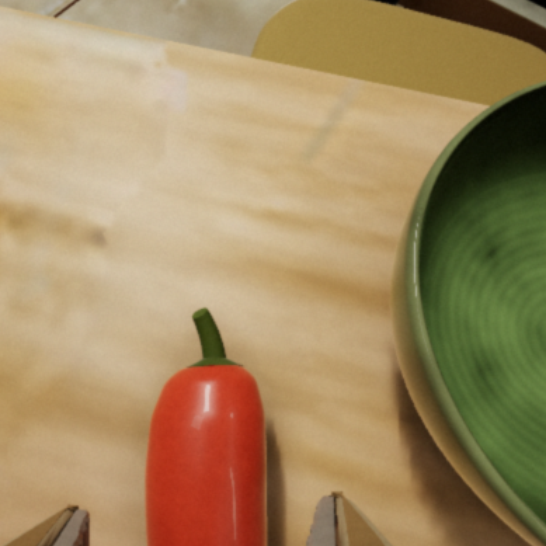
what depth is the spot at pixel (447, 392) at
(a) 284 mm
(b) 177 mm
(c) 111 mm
c
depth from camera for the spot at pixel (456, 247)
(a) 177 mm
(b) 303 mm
a
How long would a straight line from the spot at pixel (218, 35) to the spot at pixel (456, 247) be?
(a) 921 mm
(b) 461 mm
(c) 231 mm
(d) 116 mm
a
